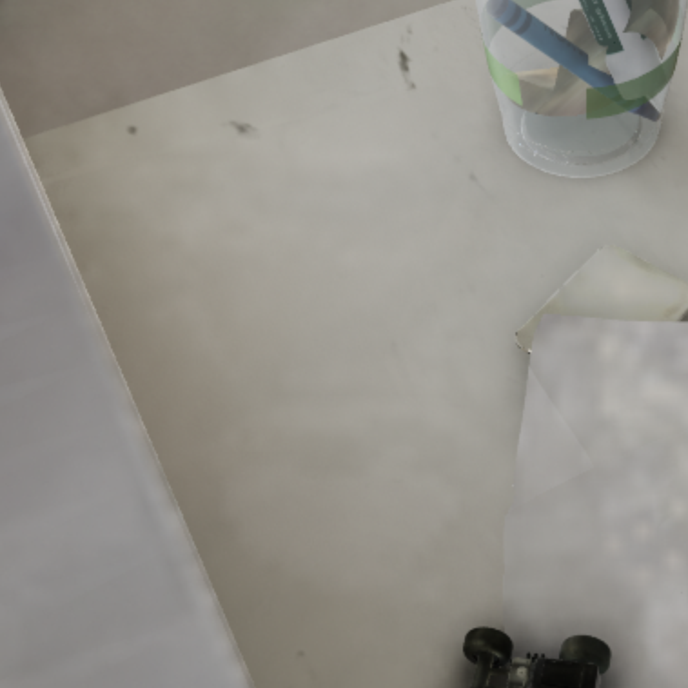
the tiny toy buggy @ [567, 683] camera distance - 41.2 cm.
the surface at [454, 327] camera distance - 51.3 cm.
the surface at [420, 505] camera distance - 47.1 cm.
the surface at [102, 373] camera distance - 41.8 cm.
